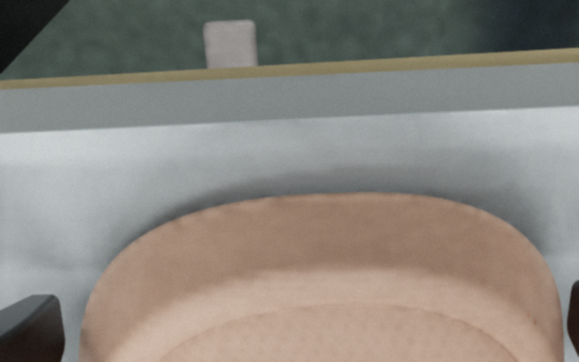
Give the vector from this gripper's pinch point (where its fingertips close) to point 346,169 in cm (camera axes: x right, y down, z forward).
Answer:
(0.5, -2.5, -0.2)

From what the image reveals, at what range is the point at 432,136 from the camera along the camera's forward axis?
106 mm

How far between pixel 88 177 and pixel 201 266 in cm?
3.2

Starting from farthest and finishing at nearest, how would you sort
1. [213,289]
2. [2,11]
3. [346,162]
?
[2,11] > [346,162] > [213,289]

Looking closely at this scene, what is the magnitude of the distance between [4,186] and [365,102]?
6.3cm

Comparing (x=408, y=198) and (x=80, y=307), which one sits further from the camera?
(x=80, y=307)

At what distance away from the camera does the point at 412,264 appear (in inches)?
3.38

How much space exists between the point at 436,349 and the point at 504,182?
1.29 inches

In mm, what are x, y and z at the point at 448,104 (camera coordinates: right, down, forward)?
(26, -13, 106)

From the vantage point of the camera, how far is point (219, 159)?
0.11m

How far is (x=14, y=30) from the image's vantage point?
19.47 inches

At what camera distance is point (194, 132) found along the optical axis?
104 mm

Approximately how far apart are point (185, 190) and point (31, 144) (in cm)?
2.6

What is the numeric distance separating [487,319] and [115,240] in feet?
0.21

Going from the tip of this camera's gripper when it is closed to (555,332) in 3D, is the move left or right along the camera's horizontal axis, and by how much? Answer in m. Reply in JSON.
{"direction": "right", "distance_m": 0.037}

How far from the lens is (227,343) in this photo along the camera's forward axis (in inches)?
3.69

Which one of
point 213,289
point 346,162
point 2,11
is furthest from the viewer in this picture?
point 2,11

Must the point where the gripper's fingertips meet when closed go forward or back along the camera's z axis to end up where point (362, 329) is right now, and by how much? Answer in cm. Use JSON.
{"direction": "back", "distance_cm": 1.7}

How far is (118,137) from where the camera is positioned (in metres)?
0.10

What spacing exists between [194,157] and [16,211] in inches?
1.29

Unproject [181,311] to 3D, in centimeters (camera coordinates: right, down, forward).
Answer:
(-1.5, 1.8, 8.7)

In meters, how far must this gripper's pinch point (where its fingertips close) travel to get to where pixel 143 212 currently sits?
0.04

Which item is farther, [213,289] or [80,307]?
[80,307]

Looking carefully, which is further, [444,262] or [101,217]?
[101,217]

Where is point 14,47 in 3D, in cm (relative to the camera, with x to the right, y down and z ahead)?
(-21.7, -10.6, 50.7)

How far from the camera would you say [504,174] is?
11.0 cm

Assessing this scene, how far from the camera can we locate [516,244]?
0.10 m
